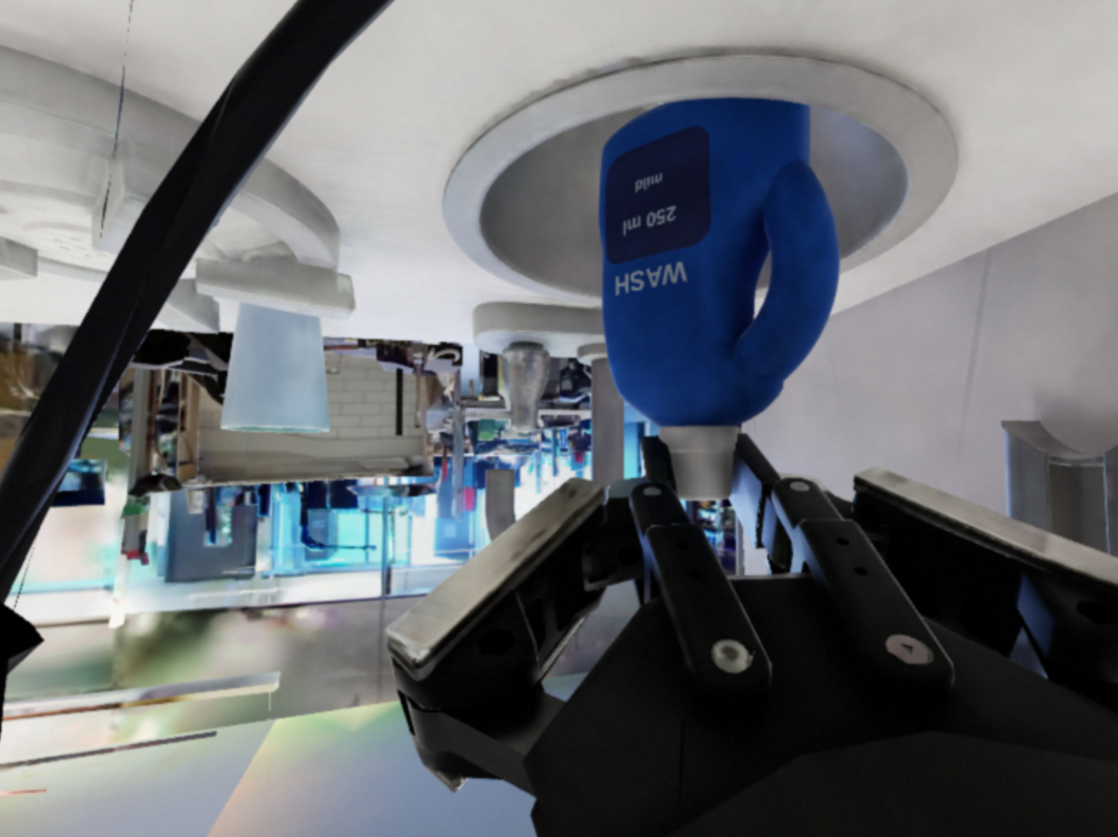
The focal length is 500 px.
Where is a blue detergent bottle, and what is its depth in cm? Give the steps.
Location: (690, 221)
Endpoints: (602, 266), (840, 257)
Span in the image = √((840 − 602)² + (266 − 257)²) = 238 px
Real span ≈ 7.1 cm
Depth = focal length × real span ÷ span in the image = 500 × 7.1 ÷ 238 = 14.9 cm
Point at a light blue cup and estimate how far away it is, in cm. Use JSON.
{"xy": [275, 381], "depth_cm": 24.8}
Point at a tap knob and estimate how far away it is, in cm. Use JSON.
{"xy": [523, 385], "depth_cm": 27.7}
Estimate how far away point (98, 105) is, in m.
0.108
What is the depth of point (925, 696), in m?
0.068
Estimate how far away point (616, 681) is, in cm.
7.7
